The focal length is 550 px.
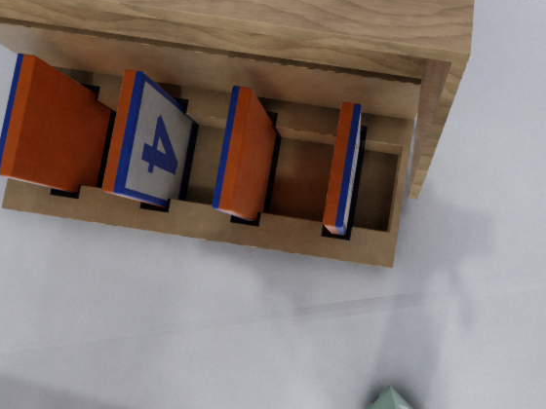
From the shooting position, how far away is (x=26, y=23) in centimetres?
23.4

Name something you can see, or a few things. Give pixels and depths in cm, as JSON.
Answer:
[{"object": "number tile", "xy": [336, 191], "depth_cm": 21.3}]

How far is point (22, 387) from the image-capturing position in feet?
1.004

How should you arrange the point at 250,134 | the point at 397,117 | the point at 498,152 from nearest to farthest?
the point at 250,134, the point at 397,117, the point at 498,152

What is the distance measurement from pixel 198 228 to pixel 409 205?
0.359 ft

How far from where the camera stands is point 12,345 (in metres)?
0.309

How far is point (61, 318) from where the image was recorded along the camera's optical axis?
0.307 meters

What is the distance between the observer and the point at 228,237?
0.266 meters

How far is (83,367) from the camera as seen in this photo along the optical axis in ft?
0.992

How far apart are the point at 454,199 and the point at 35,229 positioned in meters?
0.225

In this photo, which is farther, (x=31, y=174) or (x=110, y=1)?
(x=31, y=174)

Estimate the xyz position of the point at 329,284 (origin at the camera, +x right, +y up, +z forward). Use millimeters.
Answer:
(30, -42, 287)

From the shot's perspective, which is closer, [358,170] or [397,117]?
[397,117]

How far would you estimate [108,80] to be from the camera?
28.3cm

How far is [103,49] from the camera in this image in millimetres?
243

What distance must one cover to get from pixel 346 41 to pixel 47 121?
0.170 meters

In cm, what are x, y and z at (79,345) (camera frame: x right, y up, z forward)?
(-10.0, -7.4, 30.4)

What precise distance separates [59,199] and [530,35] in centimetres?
25.7
